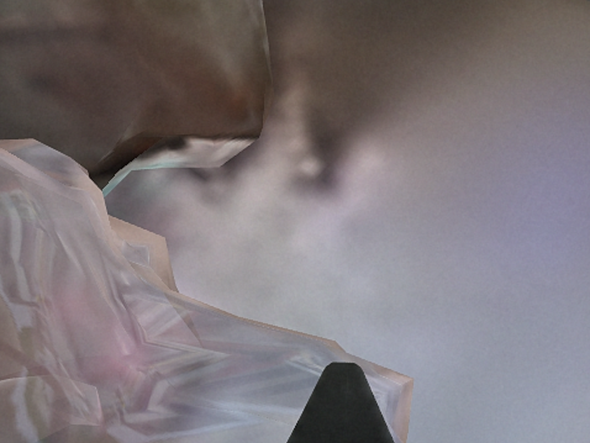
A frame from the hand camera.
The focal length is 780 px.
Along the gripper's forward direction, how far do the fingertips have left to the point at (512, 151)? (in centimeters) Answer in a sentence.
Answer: Projected onto the approach axis, the distance from the fingertips to the point at (512, 151) comes to 10.7 cm.
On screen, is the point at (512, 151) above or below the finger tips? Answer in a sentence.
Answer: In the picture, the point at (512, 151) is above the finger tips.
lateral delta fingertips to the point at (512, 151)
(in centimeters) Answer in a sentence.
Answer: Compared with the fingertips, the point at (512, 151) sits off to the side by 4.5 cm to the right.
